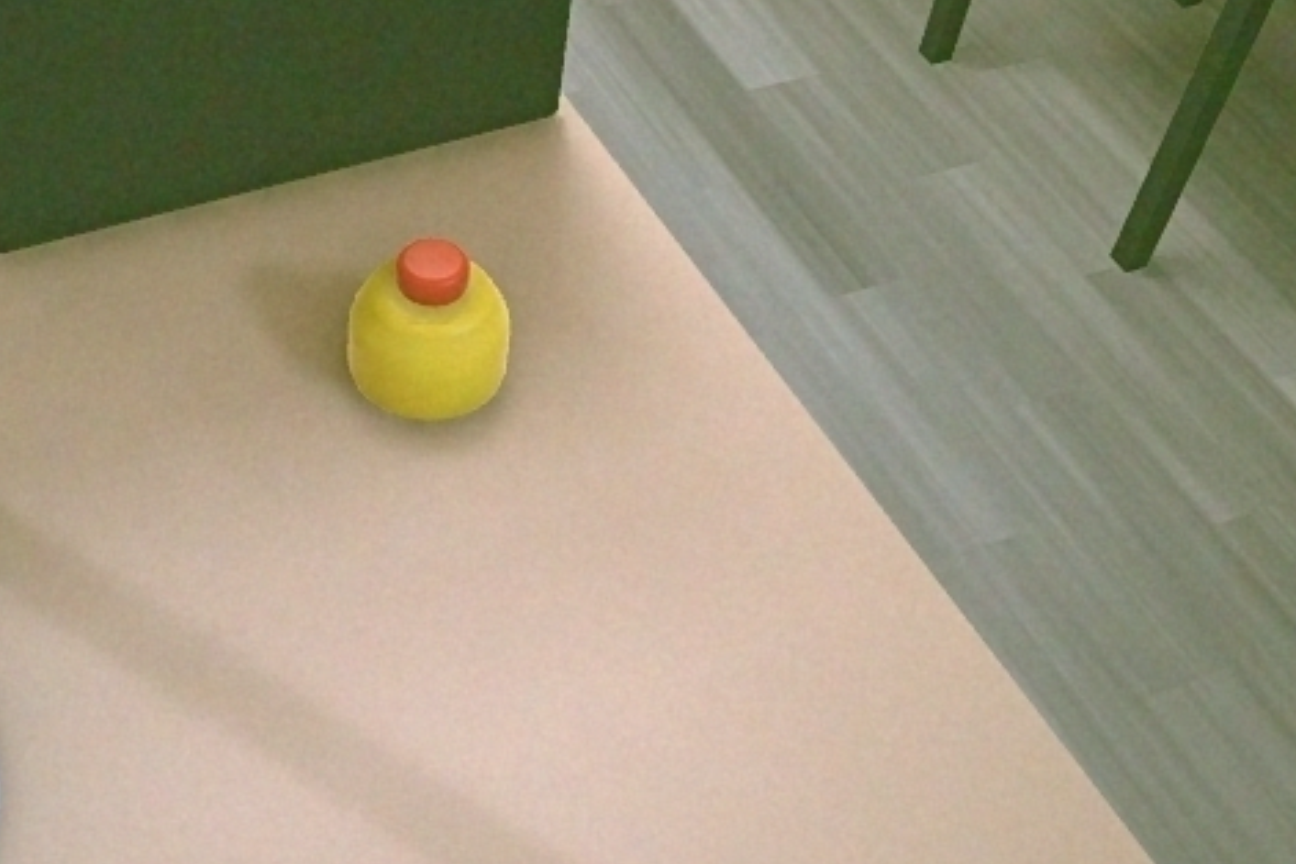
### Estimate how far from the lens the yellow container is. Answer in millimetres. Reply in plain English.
The yellow container sits about 712 mm away.

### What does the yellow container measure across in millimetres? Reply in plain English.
Probably around 60 mm.

